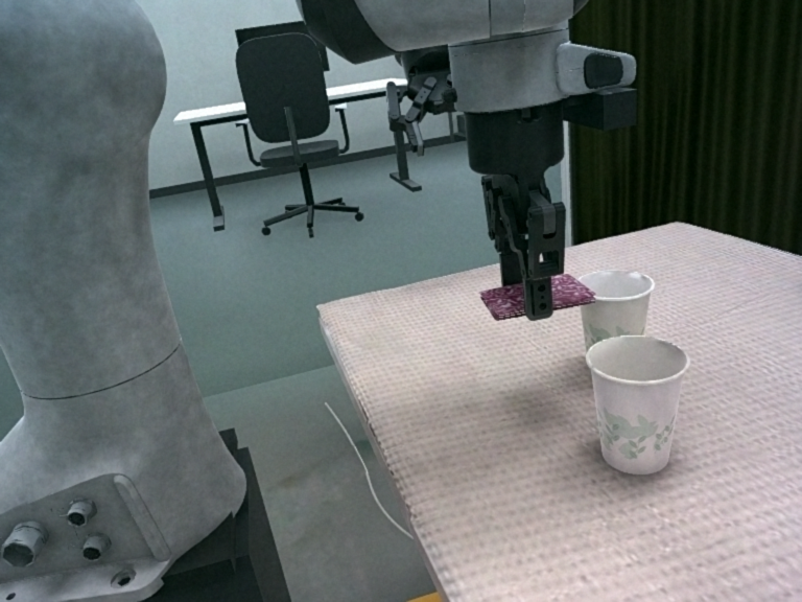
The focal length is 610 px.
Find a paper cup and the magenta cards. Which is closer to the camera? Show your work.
Paper cup: pixel (645, 412), depth ≈ 43.8 cm
Magenta cards: pixel (515, 298), depth ≈ 53.2 cm
Comparison: 43.8 < 53.2
Answer: paper cup
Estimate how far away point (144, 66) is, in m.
0.312
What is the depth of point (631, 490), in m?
0.455
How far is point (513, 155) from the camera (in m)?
0.451
